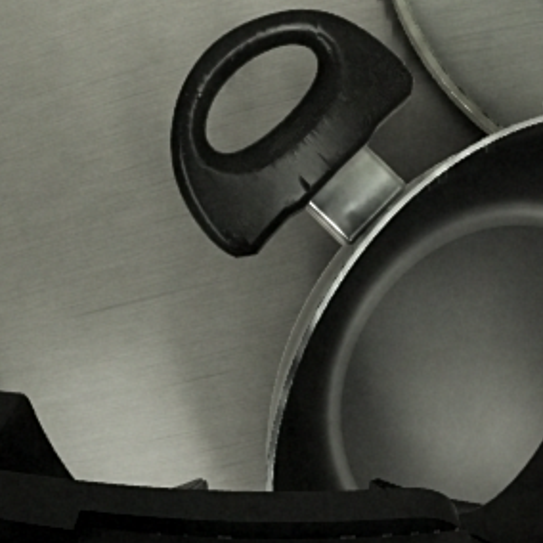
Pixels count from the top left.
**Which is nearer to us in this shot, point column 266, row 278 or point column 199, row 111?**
point column 199, row 111

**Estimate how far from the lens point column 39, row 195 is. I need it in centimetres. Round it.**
~27 centimetres

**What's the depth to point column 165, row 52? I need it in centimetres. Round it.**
~27 centimetres

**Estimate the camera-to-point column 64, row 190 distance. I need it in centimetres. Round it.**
~27 centimetres

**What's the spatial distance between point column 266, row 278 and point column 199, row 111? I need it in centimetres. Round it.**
~12 centimetres

